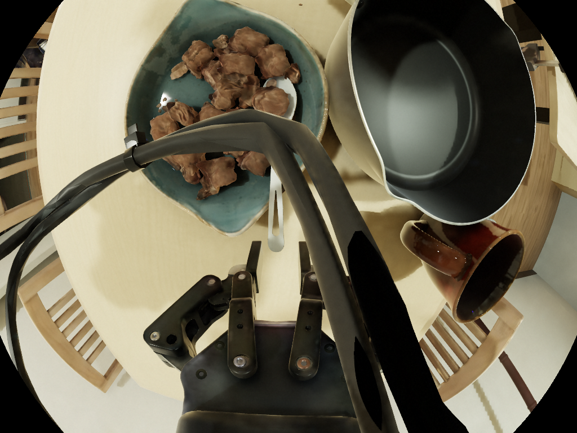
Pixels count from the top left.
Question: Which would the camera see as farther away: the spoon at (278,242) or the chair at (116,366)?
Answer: I'd go with the chair.

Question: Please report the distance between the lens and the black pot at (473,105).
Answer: Its depth is about 6.4 inches.

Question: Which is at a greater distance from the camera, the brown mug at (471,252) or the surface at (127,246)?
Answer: I'd go with the surface at (127,246).

